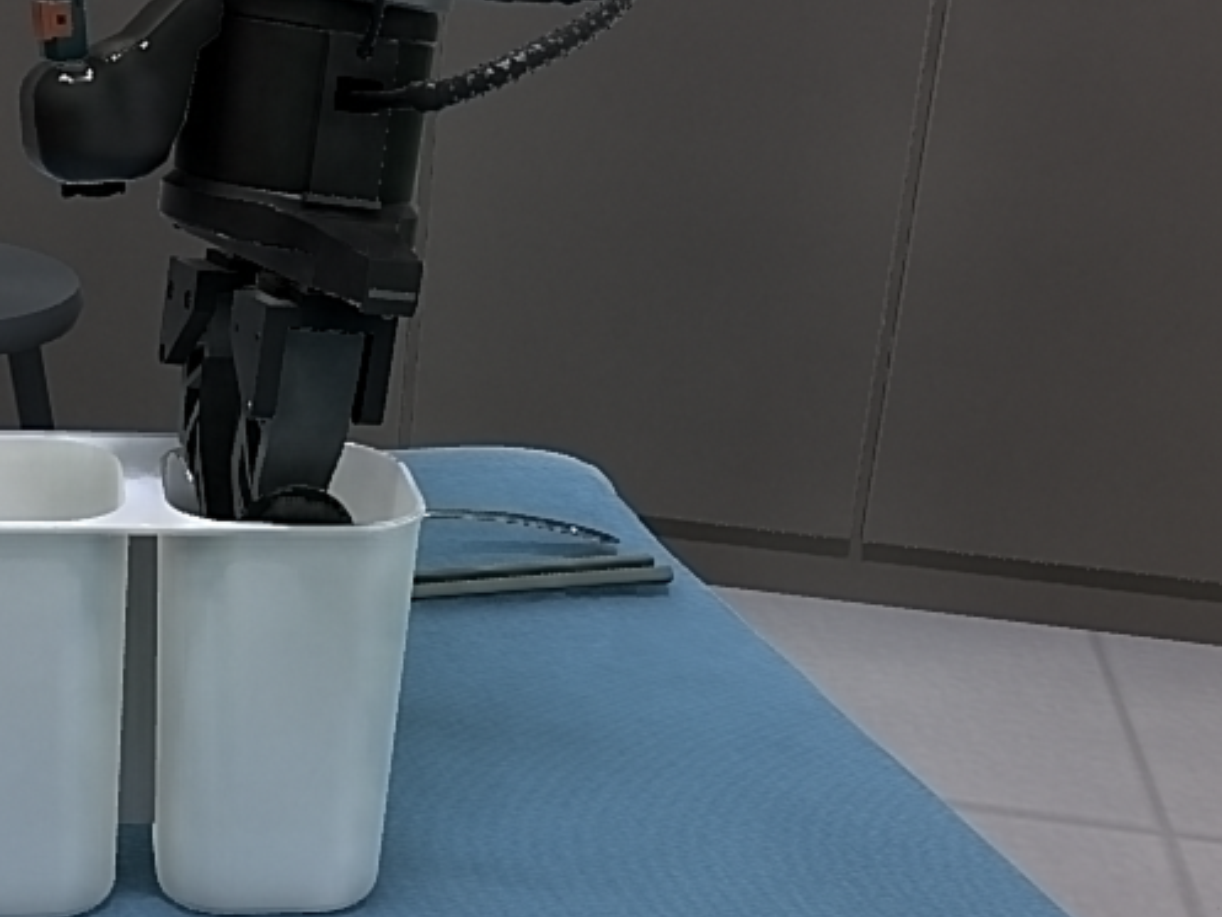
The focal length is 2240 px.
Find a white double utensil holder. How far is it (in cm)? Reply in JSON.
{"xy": [25, 588], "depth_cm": 60.9}
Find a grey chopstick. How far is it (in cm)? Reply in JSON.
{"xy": [569, 583], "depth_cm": 90.4}
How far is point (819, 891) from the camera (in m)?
0.700
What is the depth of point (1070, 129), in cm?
209.2
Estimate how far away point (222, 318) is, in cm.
65.4
